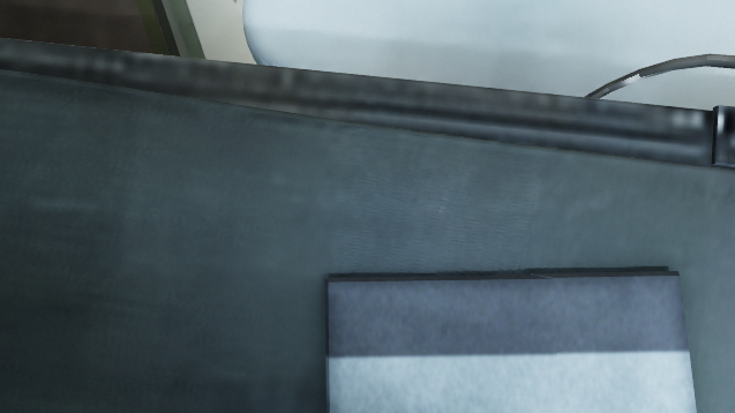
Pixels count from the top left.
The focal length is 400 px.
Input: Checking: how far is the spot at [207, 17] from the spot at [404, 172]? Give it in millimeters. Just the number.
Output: 377
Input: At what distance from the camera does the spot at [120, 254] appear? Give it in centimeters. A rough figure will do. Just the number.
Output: 13
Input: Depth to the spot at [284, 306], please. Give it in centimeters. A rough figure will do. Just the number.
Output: 13
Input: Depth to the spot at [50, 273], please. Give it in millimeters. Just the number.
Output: 127
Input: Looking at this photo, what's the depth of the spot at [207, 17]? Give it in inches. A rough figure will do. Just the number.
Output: 16
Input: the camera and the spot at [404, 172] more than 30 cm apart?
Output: Nope.
